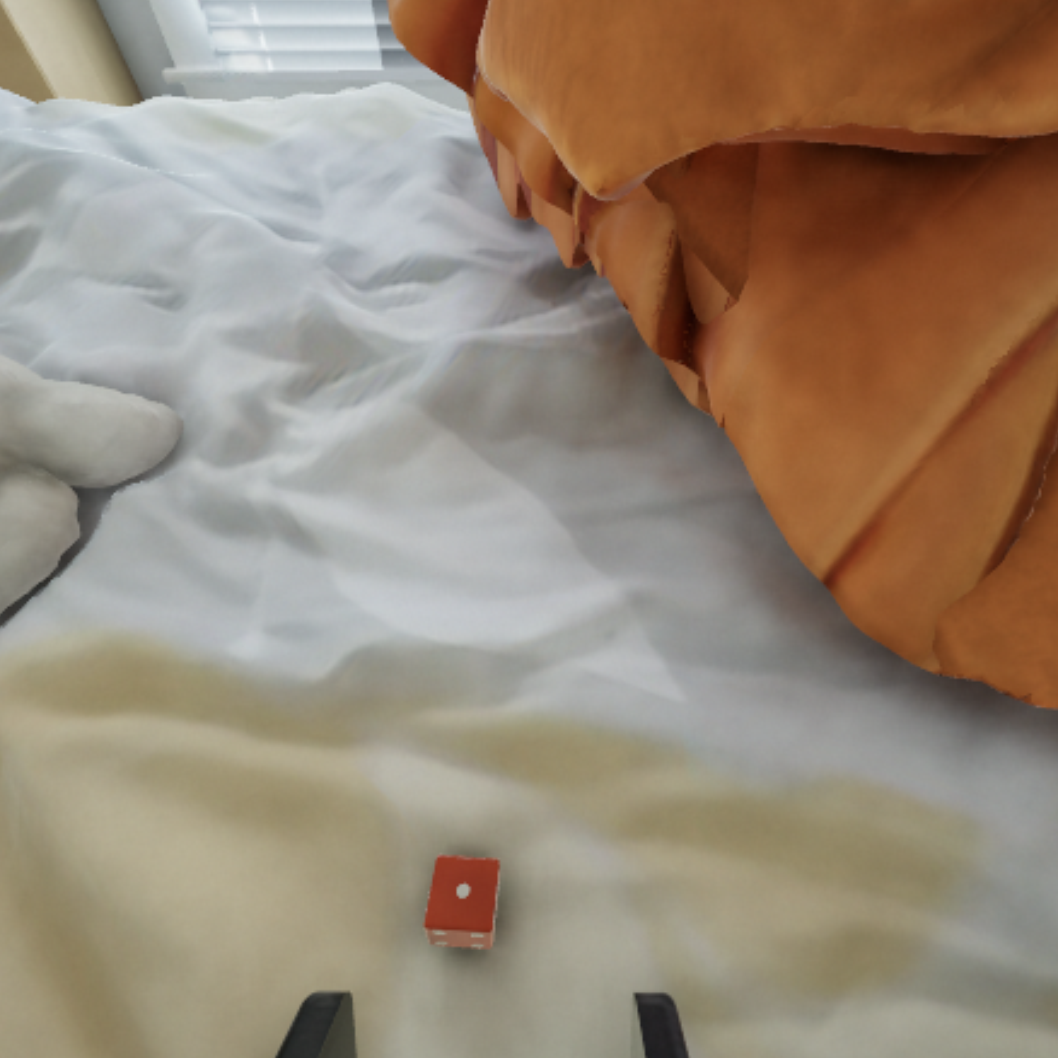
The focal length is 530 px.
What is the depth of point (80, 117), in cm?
45.6
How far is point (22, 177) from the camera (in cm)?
31.7
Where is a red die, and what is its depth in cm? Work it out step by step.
Position in the image: (464, 909)
Opposite edges: (428, 897), (497, 905)
Apparent size = √((497 - 428)² + (905 - 897)²) = 69 px
Actual size ≈ 1.6 cm
Distance from the camera = focal length · actual size / apparent size = 530 · 1.6 / 69 = 12.3 cm
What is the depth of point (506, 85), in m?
0.142
